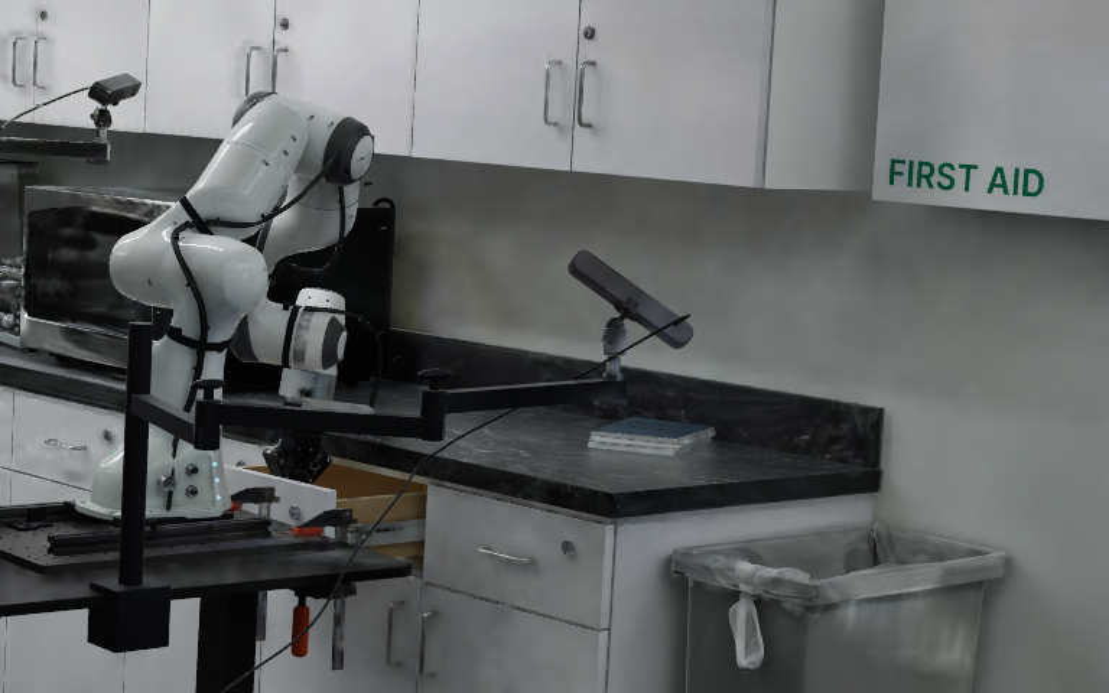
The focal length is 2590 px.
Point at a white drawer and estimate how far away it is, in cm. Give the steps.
Pixel: (568, 578)
Endpoints: (507, 603), (529, 505)
Size in the image = √((529 - 507)² + (603 - 505)²) = 100 px
Actual size ≈ 16.3 cm
Depth = focal length × actual size / size in the image = 2590 × 16.3 / 100 = 422.2 cm
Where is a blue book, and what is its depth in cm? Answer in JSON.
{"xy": [659, 432], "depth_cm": 432.8}
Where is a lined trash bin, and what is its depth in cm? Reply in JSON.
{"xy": [924, 566], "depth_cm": 388.8}
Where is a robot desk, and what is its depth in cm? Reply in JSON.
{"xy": [142, 588], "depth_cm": 327.5}
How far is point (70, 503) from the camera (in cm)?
365.0
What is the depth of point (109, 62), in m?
5.26
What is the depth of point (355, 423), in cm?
299.0
